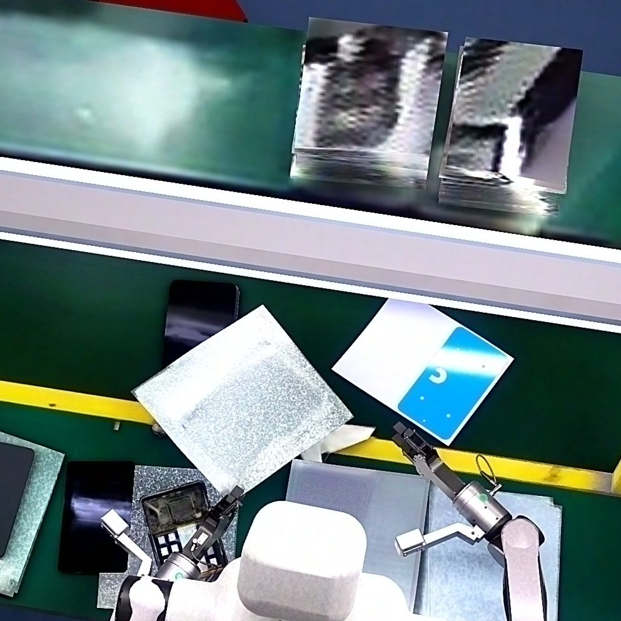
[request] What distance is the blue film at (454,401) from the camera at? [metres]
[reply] 2.83
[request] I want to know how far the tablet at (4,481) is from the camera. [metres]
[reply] 2.72
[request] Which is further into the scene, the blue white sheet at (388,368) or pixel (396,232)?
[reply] blue white sheet at (388,368)
